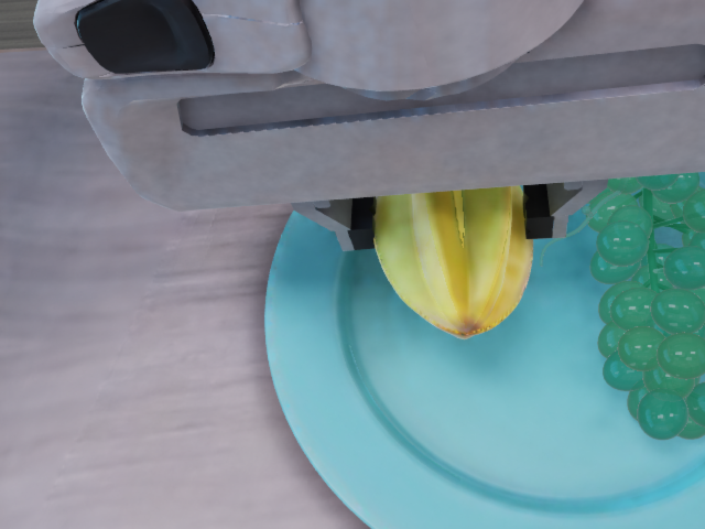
Is the separation between the point at [258, 40] and the camera under 20 centimeters? True or false? true
is the point at [362, 255] closer than 50 centimeters to the camera
True or false? true
Estimate how far from the lens the point at [571, 428] is. (Unit: centimetres) Number only. 28.4
At what distance from the camera does the point at [313, 207] appear? (Unit: centimetres) Number only. 25.3
I'm trying to figure out if the point at [436, 282] or the point at [285, 422] is closer to the camera. Which? point at [436, 282]
Camera distance of the point at [596, 489]? (Unit: centimetres) Number only. 27.2
